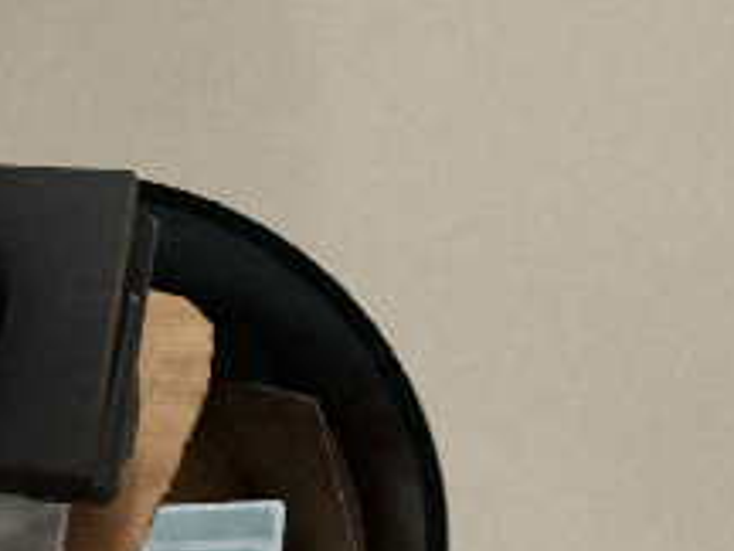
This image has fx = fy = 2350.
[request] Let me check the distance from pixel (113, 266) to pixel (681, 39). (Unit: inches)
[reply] approximately 31.0 inches
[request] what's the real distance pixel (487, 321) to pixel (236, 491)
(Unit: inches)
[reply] approximately 8.0 inches
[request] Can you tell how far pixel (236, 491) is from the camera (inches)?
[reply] approximately 39.4 inches
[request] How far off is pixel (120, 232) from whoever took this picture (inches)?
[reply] approximately 19.1 inches
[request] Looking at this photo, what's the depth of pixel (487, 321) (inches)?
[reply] approximately 45.4 inches
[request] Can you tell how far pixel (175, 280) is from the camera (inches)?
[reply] approximately 35.5 inches
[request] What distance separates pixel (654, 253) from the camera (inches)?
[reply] approximately 46.5 inches
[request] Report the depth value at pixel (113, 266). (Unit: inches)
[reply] approximately 19.0 inches
